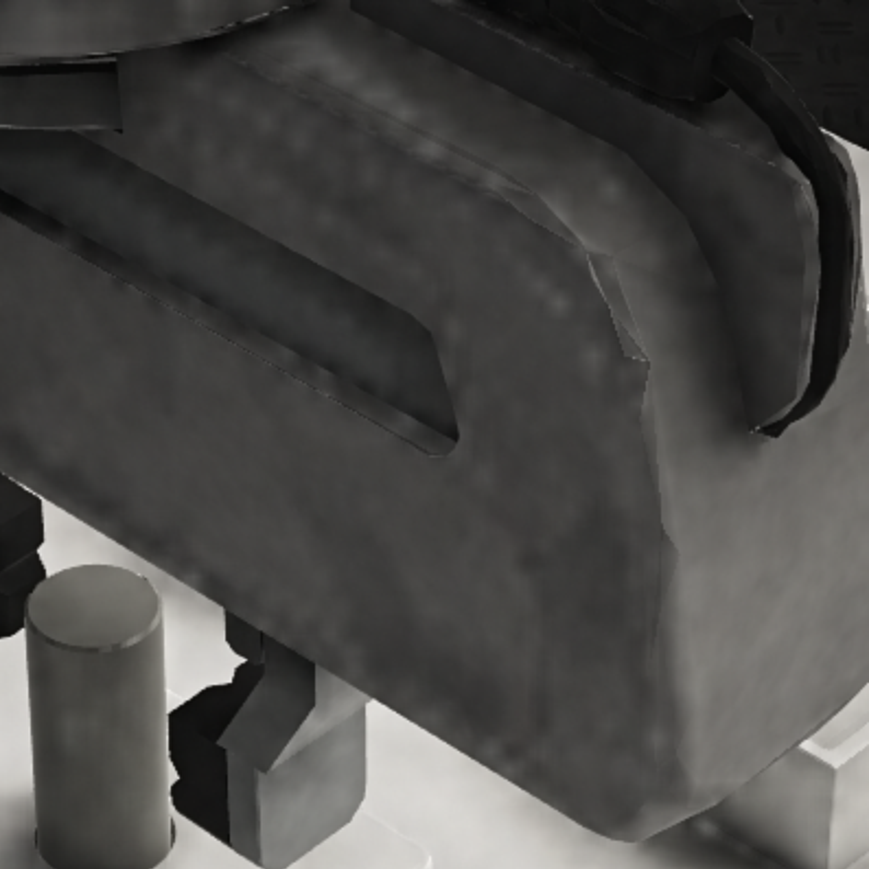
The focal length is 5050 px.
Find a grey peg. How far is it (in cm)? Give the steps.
Pixel: (108, 646)
Edge pixels: (31, 725), (166, 720)
Span in pixels = sqrt((166 - 31)^2 + (725 - 720)^2) = 135 px
Actual span: about 1.6 cm
Depth = focal length * actual span / span in pixels = 5050 * 1.6 / 135 = 59.9 cm
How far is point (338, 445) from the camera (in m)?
0.507
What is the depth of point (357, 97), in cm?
48.3
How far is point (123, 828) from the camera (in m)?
0.598
